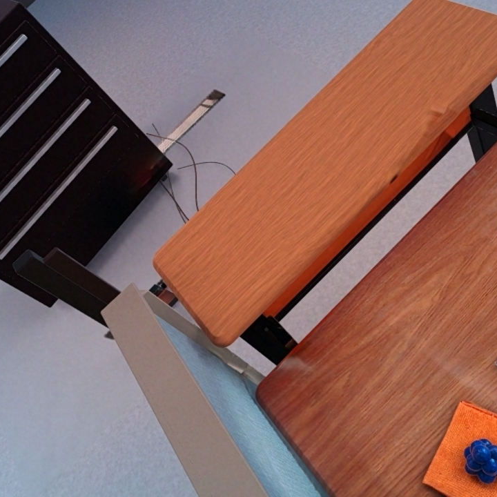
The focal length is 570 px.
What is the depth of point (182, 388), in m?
0.606
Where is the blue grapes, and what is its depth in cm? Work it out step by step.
Pixel: (480, 452)
Edge pixels: (477, 476), (495, 445)
Size in the image = √((495 − 477)² + (476 − 445)²) = 36 px
Physical size ≈ 4.0 cm
Depth = focal length × physical size / size in the image = 570 × 4.0 / 36 = 63.3 cm
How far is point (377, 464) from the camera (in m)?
0.697
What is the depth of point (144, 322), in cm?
68.0
